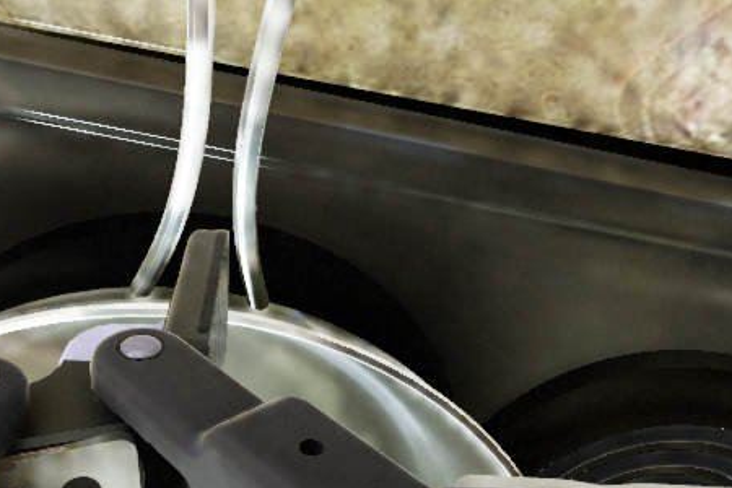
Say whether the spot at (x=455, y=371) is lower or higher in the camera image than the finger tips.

lower

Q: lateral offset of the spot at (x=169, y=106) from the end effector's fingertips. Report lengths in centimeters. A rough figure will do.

8 cm to the left

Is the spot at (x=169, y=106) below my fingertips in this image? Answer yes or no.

no

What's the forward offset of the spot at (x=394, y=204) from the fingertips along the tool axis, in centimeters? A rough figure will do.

17 cm

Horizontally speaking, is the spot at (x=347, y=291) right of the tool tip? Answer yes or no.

no

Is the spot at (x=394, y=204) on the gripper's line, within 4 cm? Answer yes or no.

no

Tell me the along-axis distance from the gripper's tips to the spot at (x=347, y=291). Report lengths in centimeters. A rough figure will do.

16 cm

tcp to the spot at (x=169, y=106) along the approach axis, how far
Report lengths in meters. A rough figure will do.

0.15 m

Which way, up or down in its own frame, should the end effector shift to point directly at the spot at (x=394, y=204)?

down

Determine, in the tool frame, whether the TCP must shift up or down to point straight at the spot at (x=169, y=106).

down

